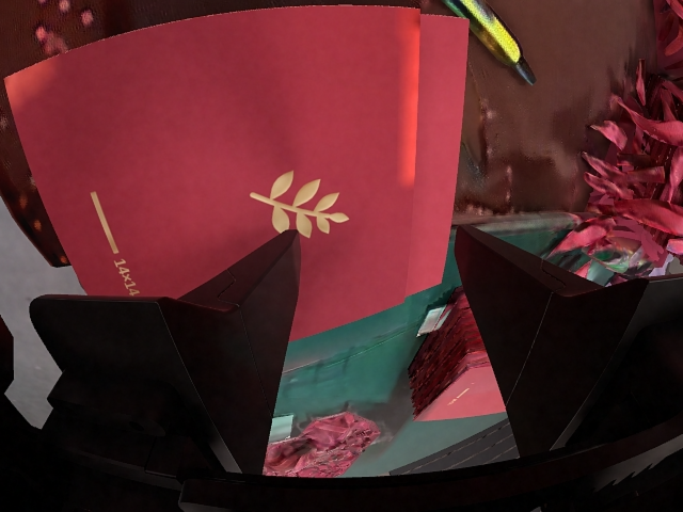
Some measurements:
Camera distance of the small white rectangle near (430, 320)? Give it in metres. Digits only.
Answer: 0.317
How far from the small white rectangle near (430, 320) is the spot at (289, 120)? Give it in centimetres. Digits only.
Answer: 25.3
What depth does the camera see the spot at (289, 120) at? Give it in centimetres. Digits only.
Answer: 10.9
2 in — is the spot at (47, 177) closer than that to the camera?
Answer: No
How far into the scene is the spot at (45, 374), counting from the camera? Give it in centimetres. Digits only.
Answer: 89.0
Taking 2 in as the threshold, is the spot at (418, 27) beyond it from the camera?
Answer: Yes
